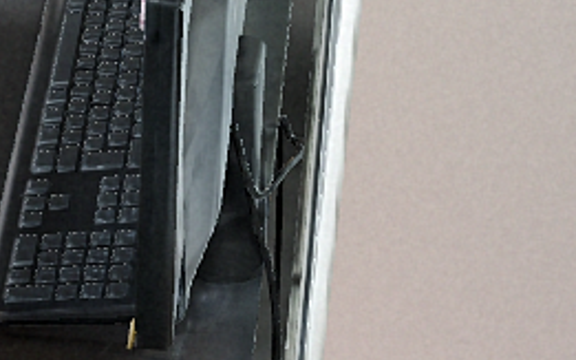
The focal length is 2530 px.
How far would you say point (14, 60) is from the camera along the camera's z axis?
2123 millimetres

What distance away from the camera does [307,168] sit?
3.057m

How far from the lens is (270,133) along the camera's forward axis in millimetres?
2074

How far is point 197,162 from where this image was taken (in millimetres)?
1733

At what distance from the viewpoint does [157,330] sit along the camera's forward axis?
174.9 cm

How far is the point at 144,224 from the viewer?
1682 millimetres

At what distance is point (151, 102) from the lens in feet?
5.288

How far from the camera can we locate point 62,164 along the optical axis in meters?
1.991

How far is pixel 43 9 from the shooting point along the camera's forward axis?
2.179 metres
